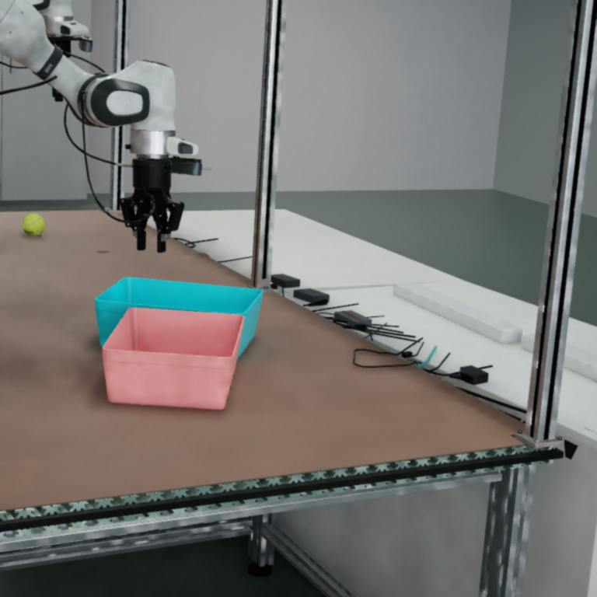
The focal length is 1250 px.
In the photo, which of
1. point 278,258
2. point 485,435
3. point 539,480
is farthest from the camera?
point 278,258

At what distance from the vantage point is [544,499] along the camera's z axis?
2424 millimetres

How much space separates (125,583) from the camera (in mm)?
3203

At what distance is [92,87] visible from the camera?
235.5 centimetres

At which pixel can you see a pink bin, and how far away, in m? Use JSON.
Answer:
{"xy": [140, 374], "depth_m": 2.265}

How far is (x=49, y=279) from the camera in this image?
3.222m

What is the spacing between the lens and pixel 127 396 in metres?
2.282

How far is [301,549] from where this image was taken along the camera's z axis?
310.9 cm

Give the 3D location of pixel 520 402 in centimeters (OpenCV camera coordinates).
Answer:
(44.0, 20.6, 247.5)

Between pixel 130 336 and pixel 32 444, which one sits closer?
pixel 32 444

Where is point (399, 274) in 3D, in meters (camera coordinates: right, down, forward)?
(0.290, -0.071, 3.599)

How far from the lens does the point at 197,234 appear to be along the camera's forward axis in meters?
4.002

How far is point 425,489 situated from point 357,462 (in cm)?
17.8

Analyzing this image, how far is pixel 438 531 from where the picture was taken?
2727 mm

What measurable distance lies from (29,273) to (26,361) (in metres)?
0.812

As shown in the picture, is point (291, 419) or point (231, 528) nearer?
point (291, 419)

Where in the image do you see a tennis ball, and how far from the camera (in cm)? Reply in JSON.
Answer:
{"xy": [32, 224], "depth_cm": 372.8}

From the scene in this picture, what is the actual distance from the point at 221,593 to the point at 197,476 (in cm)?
130.4

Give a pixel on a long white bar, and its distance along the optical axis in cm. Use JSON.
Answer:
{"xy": [472, 315], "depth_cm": 301.8}

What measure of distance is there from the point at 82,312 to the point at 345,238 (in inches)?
54.00
